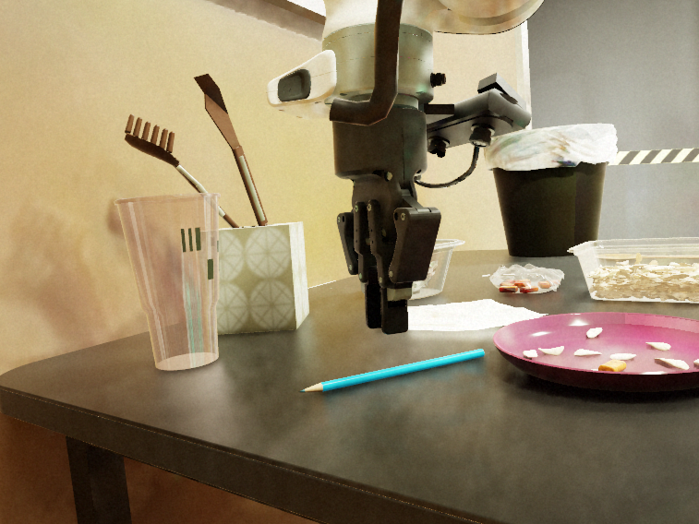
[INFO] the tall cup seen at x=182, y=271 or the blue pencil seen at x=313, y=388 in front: The blue pencil
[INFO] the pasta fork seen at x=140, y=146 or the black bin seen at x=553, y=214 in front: The pasta fork
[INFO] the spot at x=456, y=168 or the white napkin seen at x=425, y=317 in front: The white napkin seen at x=425, y=317
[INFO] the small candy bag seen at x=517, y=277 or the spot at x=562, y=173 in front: The small candy bag seen at x=517, y=277
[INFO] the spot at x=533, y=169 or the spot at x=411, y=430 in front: The spot at x=411, y=430
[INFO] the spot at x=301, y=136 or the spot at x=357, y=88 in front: The spot at x=357, y=88
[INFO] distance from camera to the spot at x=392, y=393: 408 mm
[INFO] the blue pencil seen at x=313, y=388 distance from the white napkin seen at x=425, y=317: 264 mm
